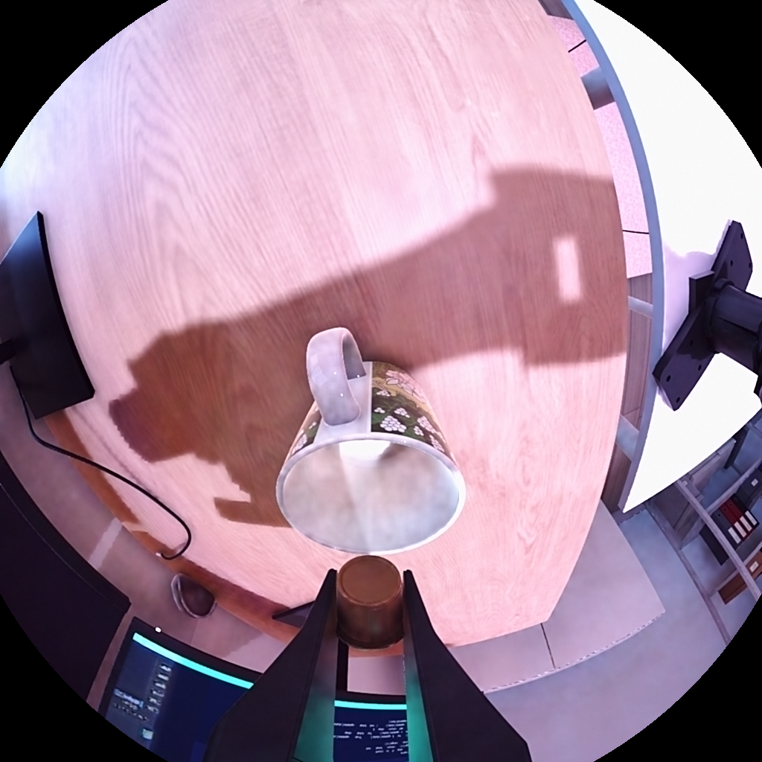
fingertip-to-floral coffee cup at pixel x=357, y=436 displacement (cm; positive means right and up and forward): [-0.5, 5.1, 2.0]
gripper tip distance to the black cable at pixel x=65, y=452 (cm): 27.5
